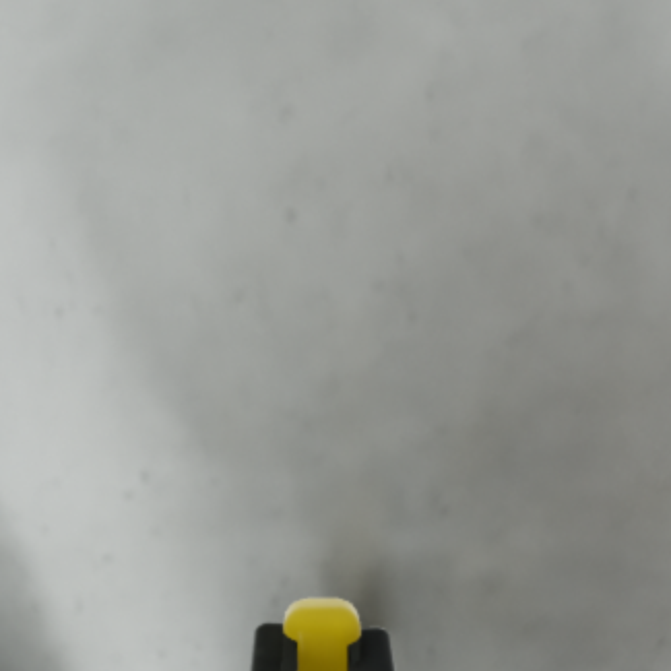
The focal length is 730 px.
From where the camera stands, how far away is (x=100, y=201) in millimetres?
140

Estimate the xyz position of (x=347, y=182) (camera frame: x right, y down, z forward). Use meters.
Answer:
(0.002, -0.030, 0.140)

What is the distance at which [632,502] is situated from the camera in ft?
0.468

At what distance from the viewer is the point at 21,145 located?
0.140 metres

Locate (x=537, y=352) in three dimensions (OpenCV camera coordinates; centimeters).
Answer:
(4.0, 0.4, 14.1)

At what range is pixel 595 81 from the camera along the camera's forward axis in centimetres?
13.9

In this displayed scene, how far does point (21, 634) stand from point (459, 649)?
3.61 inches

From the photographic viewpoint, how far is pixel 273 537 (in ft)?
0.468

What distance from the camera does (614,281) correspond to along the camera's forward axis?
141 millimetres

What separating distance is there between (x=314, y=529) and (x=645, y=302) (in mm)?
80

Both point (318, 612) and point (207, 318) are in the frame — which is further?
point (207, 318)

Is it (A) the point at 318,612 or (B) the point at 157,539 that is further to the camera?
(B) the point at 157,539

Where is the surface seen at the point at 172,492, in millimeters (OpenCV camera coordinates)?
(-32, 32, 142)

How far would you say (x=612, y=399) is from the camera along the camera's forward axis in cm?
14.2

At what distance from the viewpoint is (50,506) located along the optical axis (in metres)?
0.143

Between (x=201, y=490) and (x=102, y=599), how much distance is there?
0.034 metres

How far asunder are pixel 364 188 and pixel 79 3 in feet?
0.242

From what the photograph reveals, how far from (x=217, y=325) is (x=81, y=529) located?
0.052 m

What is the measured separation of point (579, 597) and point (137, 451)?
0.310 ft

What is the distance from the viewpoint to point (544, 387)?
0.142 meters
